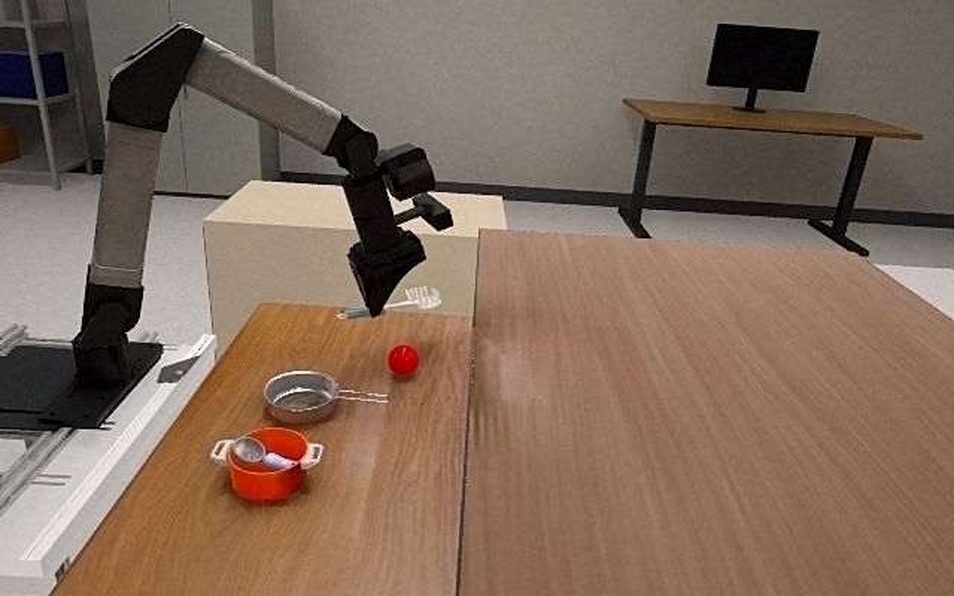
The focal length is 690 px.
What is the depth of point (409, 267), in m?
0.996
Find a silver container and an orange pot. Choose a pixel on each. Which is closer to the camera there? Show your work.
Silver container: at (309, 391), depth ~ 94.8 cm
Orange pot: at (272, 438), depth ~ 80.0 cm
Depths: 80.0 < 94.8
Closer to the camera: orange pot
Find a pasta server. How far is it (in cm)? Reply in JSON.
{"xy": [428, 303], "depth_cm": 106.2}
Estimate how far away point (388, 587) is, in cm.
64.4
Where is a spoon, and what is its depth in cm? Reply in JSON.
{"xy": [242, 449], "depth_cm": 77.2}
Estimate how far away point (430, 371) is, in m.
1.023
